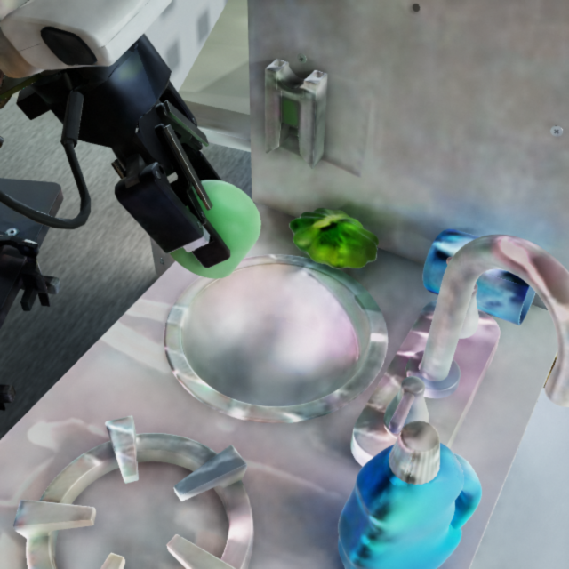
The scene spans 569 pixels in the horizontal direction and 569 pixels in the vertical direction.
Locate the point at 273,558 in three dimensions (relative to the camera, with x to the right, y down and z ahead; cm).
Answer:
(-0.7, 16.2, 45.3)

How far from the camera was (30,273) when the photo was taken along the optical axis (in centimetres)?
120.5

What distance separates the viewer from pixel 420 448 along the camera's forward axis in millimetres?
360

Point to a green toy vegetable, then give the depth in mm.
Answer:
[318, 238], 613 mm

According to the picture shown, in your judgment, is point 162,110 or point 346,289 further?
point 346,289

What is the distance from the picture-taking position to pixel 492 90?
1.673 feet

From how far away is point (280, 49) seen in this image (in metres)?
0.575

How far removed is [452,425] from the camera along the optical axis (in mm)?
503

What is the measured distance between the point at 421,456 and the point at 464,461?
5.4 cm

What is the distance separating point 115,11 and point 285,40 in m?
0.218

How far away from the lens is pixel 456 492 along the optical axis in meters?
0.385

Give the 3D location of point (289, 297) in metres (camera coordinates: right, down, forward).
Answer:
(0.004, 0.011, 0.646)

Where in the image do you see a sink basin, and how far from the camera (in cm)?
[251, 364], 63.6 cm

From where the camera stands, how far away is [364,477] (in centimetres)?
39.0

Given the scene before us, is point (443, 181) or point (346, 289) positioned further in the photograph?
point (346, 289)

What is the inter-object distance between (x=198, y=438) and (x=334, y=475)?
0.093m

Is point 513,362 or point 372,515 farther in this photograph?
point 513,362

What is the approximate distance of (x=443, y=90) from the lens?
528 millimetres

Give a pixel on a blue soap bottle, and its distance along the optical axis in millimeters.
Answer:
[402,528], 385 millimeters

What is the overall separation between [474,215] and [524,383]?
13.0 centimetres
